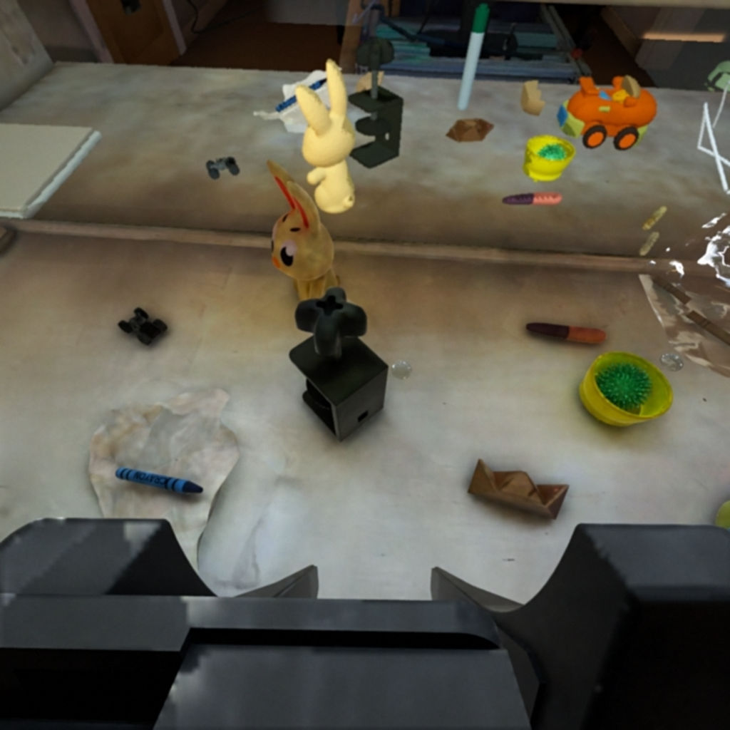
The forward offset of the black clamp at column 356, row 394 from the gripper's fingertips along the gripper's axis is 4.5 inches.
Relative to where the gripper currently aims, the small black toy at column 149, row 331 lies 8.1 inches to the left and 1.5 inches up.
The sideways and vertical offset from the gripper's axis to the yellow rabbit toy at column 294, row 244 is 2.5 inches to the left and 4.6 inches up.
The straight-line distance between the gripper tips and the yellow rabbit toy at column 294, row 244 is 9.1 inches.
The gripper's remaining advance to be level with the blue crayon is 3.2 inches.
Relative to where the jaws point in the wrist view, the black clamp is 0.9 inches up.
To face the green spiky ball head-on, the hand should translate 7.7 inches to the right and 0.4 inches up.
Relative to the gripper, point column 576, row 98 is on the right.
